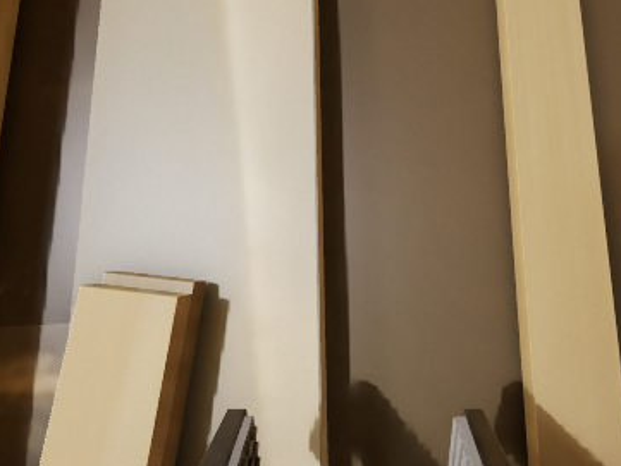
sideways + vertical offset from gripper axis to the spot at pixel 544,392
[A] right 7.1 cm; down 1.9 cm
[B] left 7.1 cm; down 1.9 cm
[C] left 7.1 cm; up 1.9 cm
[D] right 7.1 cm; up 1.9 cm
A
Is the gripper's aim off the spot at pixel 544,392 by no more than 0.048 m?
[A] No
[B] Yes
A
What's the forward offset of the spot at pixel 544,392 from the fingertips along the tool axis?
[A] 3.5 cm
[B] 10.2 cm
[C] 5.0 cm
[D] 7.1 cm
A
